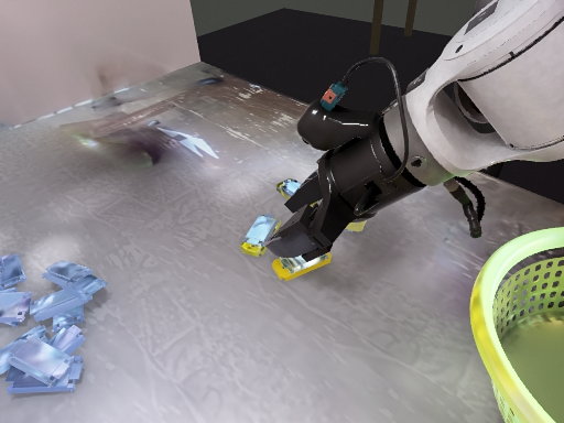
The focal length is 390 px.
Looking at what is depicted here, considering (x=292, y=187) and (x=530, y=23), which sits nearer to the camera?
(x=530, y=23)

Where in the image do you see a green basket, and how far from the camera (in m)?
(534,346), 0.336 m

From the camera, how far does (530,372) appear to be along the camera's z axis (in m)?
0.319

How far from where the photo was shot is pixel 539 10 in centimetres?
20.6

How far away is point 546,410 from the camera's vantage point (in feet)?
0.973

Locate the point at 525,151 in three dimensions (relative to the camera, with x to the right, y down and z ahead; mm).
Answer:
(162, -40, 258)

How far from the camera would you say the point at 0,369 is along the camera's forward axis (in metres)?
0.334

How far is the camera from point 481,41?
0.223 metres

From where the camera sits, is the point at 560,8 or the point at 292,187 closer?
the point at 560,8

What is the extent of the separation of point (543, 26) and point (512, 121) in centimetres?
5.7

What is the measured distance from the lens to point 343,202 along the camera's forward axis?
12.98 inches

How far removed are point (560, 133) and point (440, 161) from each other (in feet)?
0.228

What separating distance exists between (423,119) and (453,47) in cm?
4.7

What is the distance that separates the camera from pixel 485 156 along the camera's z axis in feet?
0.931

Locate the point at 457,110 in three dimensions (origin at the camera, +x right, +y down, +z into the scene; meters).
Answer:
(0.142, -0.081, 0.313)

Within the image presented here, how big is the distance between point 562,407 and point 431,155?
0.220 meters

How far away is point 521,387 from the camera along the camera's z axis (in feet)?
0.778

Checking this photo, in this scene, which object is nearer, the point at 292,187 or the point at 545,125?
the point at 545,125
